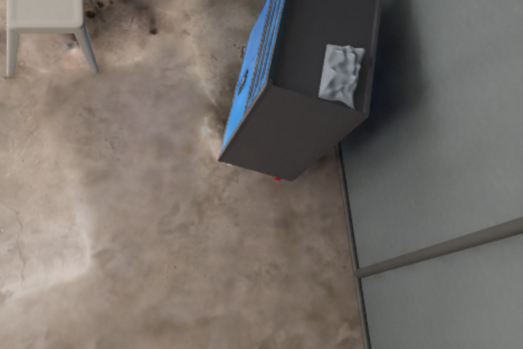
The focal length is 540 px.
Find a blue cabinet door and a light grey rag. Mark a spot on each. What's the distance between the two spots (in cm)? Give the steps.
Blue cabinet door: at (236, 105), depth ≈ 263.0 cm
Light grey rag: at (342, 77), depth ≈ 202.5 cm
Difference in the image plane ≈ 43.3 cm
Depth difference = 263.0 − 202.5 = 60.5 cm
Total distance = √(difference in the image plane² + depth difference²) = √(43.3² + 60.5²) = 74.4 cm
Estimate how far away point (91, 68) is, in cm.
282.1
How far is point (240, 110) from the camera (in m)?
2.418
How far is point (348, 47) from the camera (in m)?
2.079
